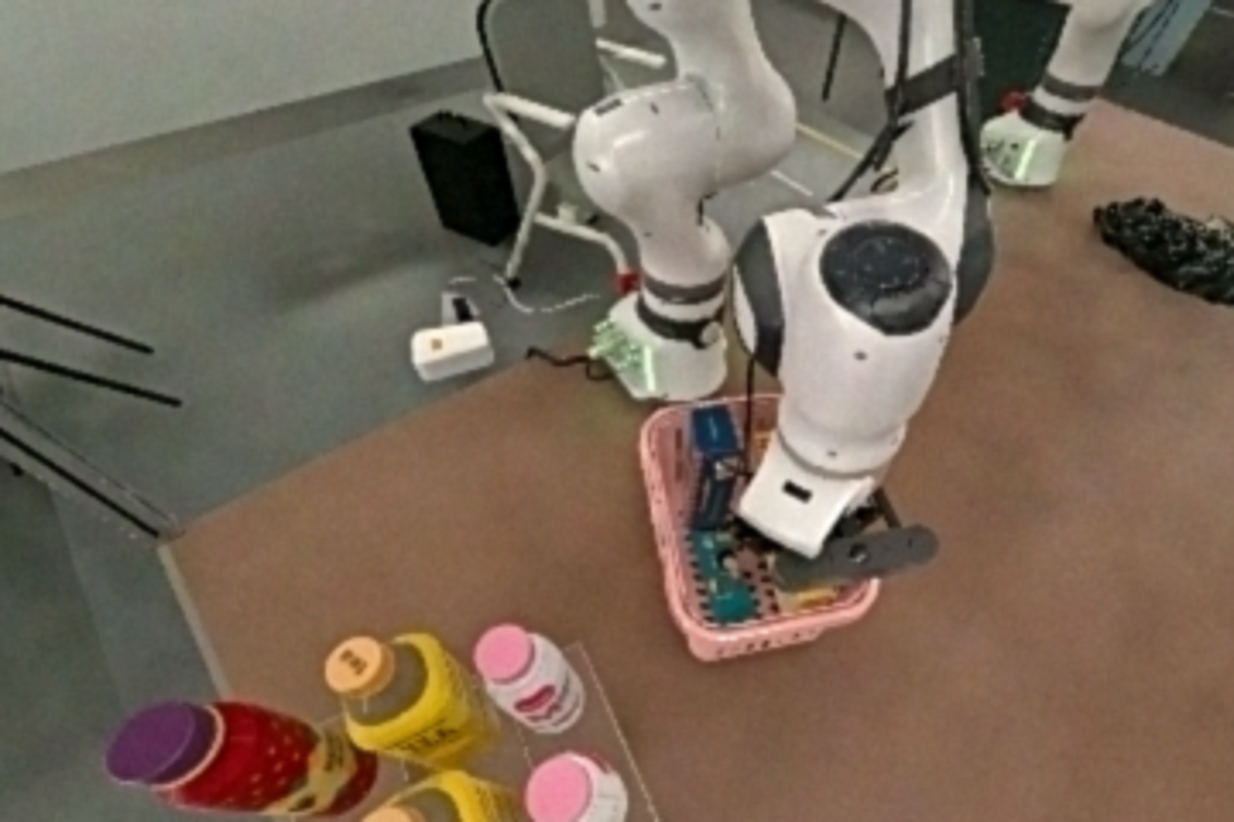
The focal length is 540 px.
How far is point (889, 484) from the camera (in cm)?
77.3
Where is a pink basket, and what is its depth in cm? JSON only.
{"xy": [663, 457], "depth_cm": 67.2}
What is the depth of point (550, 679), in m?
0.426
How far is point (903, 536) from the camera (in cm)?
39.4
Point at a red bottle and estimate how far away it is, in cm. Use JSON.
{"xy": [166, 755], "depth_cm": 25.3}
